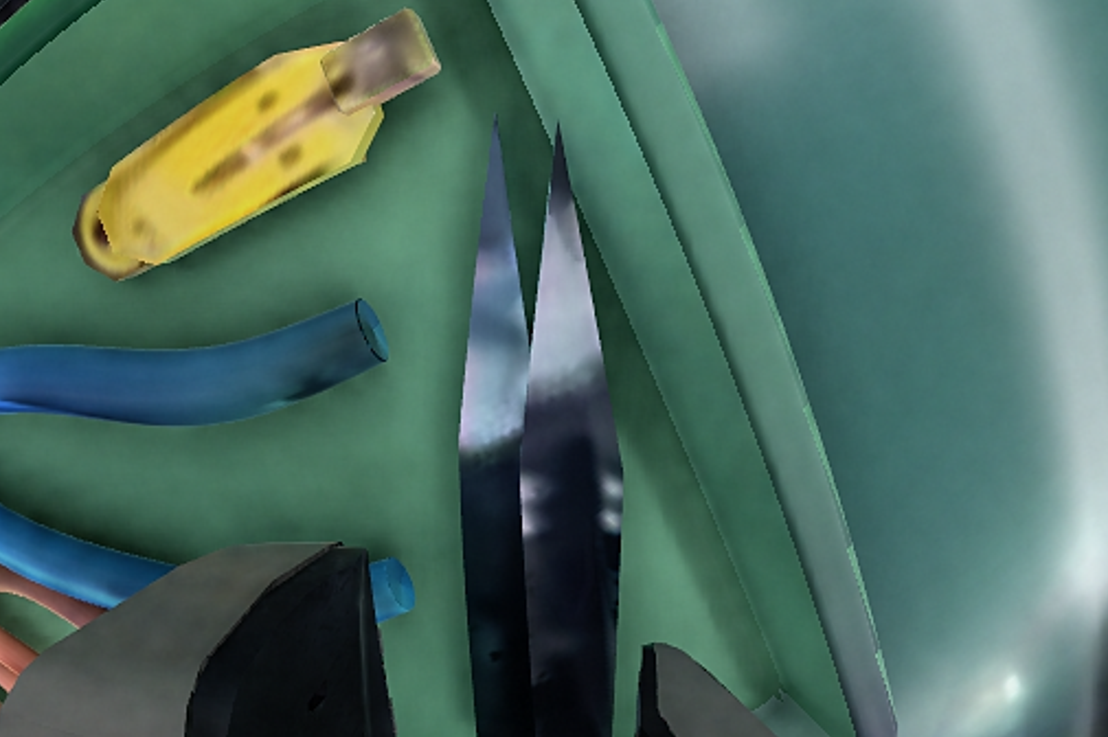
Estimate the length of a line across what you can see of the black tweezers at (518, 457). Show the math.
Real size ~ 2.1 cm
Opposite edges: (459, 457), (620, 457)
Size in pixels = 620 - 459 = 161 px
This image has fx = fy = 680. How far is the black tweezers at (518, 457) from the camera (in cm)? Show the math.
Depth = focal length * real size / size in pixels = 680 * 2.1 / 161 = 8.9 cm
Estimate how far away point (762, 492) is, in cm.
7.7
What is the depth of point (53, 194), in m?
0.086
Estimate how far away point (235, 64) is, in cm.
8.3
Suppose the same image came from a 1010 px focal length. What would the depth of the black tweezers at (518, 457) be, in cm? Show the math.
Depth = focal length * real size / size in pixels = 1010 * 2.1 / 161 = 13.2 cm
